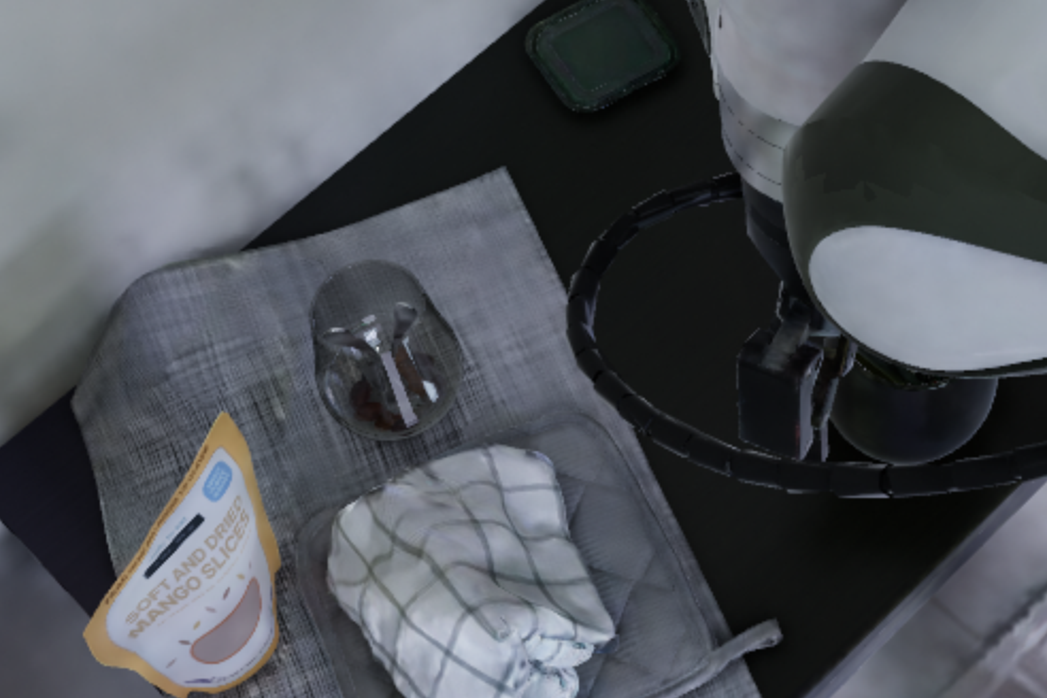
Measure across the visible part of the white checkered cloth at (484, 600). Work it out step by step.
Physical span ≈ 13.8 cm
Endpoints: (370, 645), (586, 562)
Apparent span = √((586 - 370)² + (645 - 562)²) = 231 px
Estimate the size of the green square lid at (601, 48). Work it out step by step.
Physical span ≈ 9.3 cm
Endpoints: (545, 78), (659, 18)
Apparent span = √((659 - 545)² + (78 - 18)²) = 129 px
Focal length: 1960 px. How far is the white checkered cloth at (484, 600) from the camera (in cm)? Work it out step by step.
Depth = focal length × physical span / apparent span = 1960 × 13.8 / 231 = 117.1 cm
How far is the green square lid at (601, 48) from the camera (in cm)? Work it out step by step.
Depth = focal length × physical span / apparent span = 1960 × 9.3 / 129 = 141.3 cm
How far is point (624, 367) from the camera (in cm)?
126.3
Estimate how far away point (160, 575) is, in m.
1.069
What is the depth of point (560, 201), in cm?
133.2
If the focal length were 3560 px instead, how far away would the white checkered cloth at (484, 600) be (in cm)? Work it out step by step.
Depth = focal length × physical span / apparent span = 3560 × 13.8 / 231 = 212.7 cm
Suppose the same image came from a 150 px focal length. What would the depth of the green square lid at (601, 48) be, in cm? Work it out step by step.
Depth = focal length × physical span / apparent span = 150 × 9.3 / 129 = 10.8 cm
